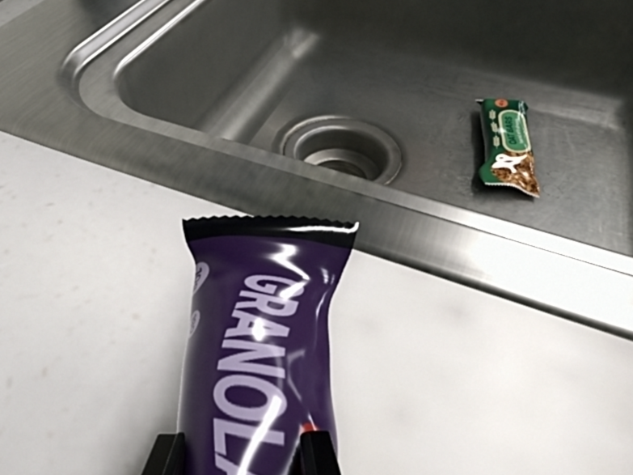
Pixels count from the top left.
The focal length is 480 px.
the green snack bar at (500,120) lateral offset from jaws (centimeters; positive means right): 22.9
end effector to the green snack bar at (500,120) axial (centimeters): 36.7
